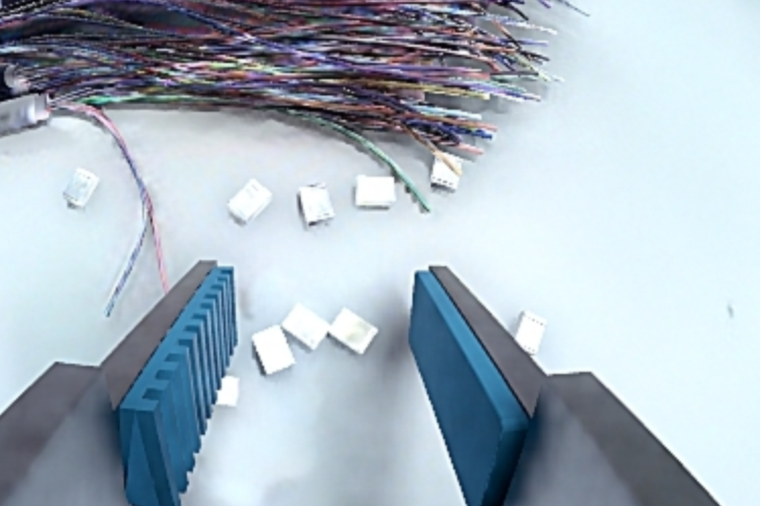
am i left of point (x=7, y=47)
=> No.
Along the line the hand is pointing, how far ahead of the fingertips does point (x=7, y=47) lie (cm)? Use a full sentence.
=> In the gripper's forward direction, the gap from the tips to point (x=7, y=47) measures 3.6 centimetres.
